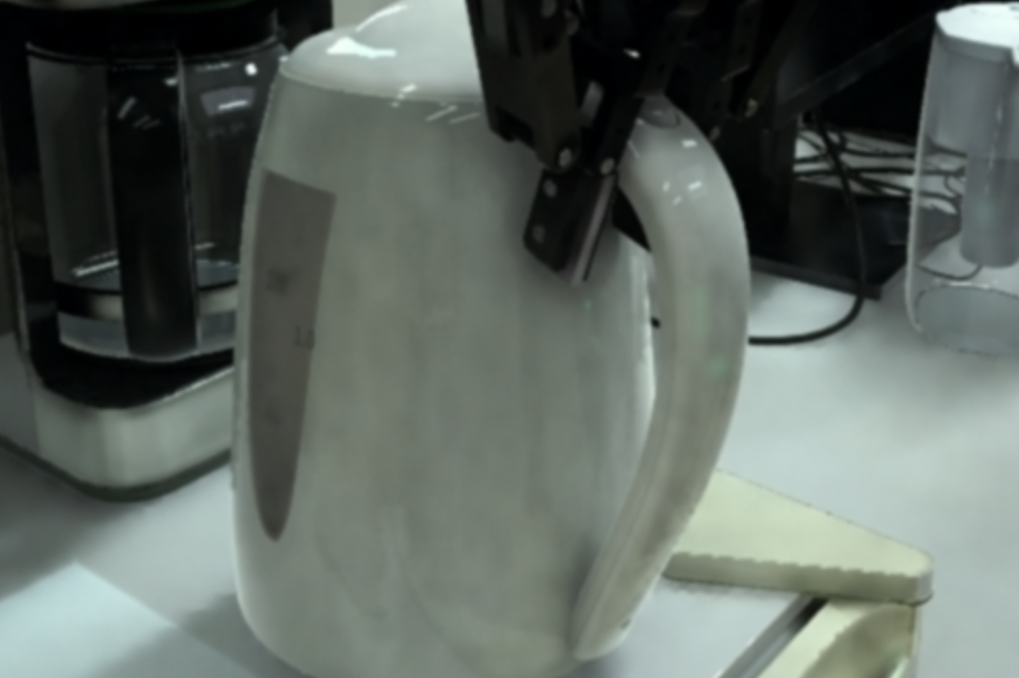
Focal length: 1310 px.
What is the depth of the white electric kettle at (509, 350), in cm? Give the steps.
Actual span ≈ 16.6 cm
Endpoints: (235, 333), (743, 365)
Span in the image = √((743 − 235)² + (365 − 333)²) = 509 px
Distance = focal length × actual span ÷ span in the image = 1310 × 16.6 ÷ 509 = 42.7 cm
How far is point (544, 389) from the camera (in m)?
0.41
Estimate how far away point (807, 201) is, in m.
1.37
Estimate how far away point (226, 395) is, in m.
0.62
